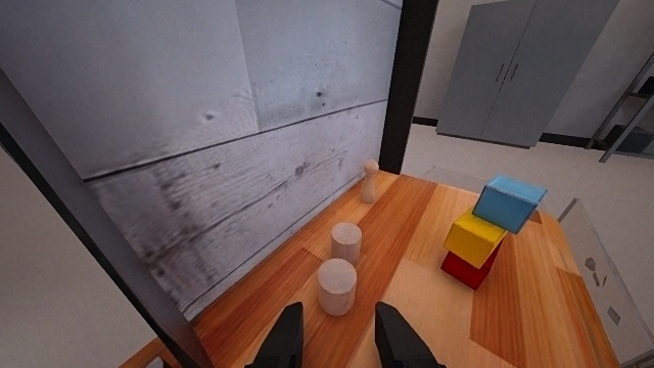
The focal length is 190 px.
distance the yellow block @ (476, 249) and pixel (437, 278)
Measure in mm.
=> roughly 48 millimeters
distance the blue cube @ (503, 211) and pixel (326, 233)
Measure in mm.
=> roughly 157 millimeters
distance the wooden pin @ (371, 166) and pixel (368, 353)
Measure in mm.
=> roughly 180 millimeters
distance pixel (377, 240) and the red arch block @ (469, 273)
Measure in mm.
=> roughly 83 millimeters
